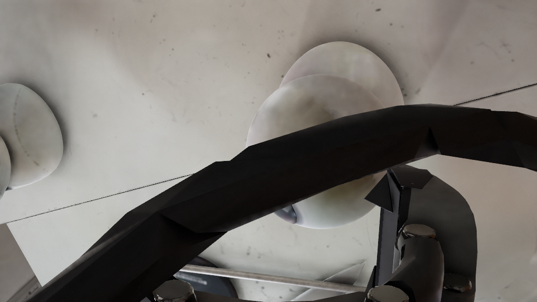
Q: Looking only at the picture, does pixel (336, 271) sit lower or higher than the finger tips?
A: lower
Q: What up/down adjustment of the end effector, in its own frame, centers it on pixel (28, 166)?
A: 4.3 centimetres down
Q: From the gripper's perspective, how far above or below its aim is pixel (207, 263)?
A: 13.0 centimetres down
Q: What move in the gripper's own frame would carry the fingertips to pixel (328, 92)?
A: 2.8 centimetres right, 3.5 centimetres up, 7.3 centimetres forward
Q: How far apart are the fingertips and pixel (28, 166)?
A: 26.9 centimetres
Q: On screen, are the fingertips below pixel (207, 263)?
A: no
